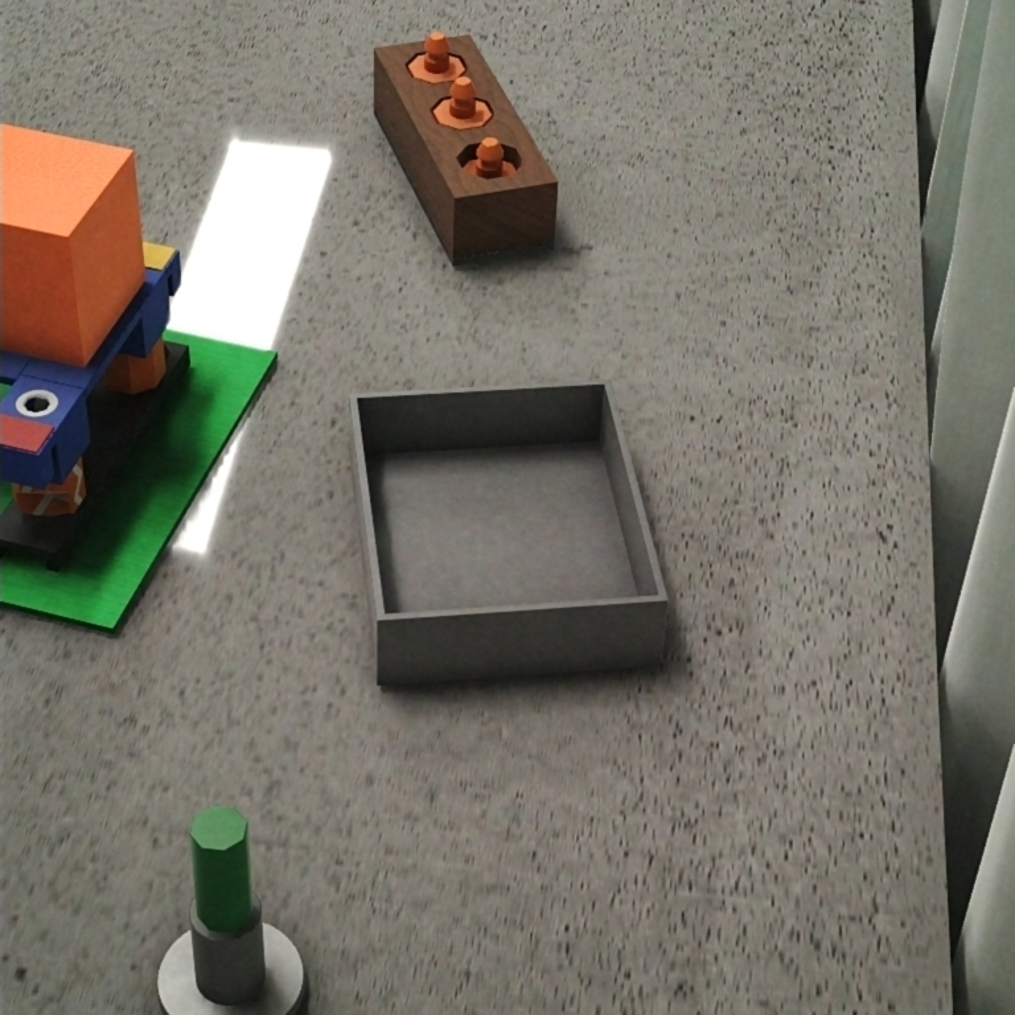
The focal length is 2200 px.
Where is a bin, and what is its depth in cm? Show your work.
Pixel: (464, 538)
Opposite edges: (359, 540), (647, 519)
Apparent span = √((647 − 359)² + (540 − 519)²) = 289 px
Actual span ≈ 10.7 cm
Depth = focal length × actual span ÷ apparent span = 2200 × 10.7 ÷ 289 = 81.5 cm
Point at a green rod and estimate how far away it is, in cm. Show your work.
Pixel: (220, 896)
Opposite edges: (192, 871), (250, 867)
Apparent span = √((250 − 192)² + (871 − 867)²) = 58 px
Actual span ≈ 1.7 cm
Depth = focal length × actual span ÷ apparent span = 2200 × 1.7 ÷ 58 = 64.5 cm
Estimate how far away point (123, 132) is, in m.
1.046
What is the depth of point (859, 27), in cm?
114.4
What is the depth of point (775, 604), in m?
0.830
